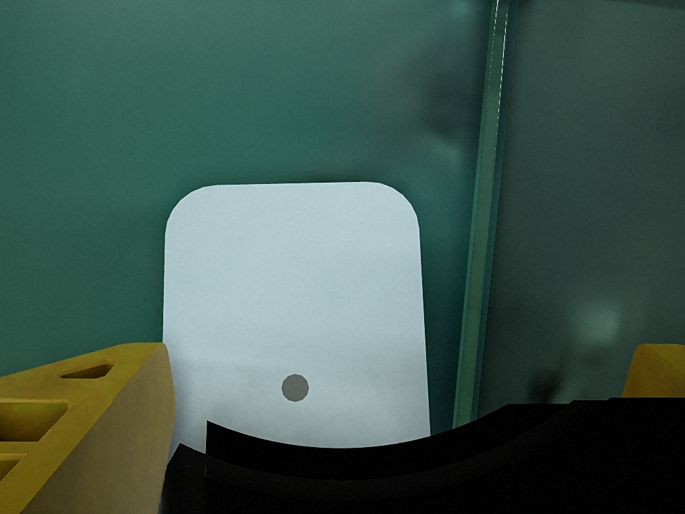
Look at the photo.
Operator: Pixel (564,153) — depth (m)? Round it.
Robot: Approx. 0.16 metres.
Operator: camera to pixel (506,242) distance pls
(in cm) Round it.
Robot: Approx. 16 centimetres.
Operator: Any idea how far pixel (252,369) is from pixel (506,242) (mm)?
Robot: Approx. 67 millimetres.
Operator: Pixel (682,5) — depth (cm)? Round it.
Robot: Approx. 16 centimetres.
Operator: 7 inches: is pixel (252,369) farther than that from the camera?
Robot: No.
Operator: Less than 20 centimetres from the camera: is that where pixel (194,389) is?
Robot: Yes.
